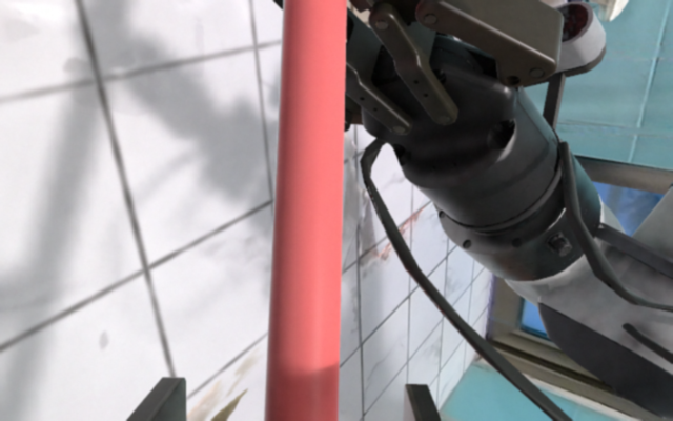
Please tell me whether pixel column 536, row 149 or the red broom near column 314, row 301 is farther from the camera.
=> Pixel column 536, row 149 sits farther back.
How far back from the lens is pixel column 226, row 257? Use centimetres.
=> About 46.9cm from the camera.
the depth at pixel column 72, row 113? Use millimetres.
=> Maybe 323mm.
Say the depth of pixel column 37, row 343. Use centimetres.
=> Pixel column 37, row 343 sits about 34.0cm away.
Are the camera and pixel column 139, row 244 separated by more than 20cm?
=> Yes
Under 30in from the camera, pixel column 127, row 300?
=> Yes
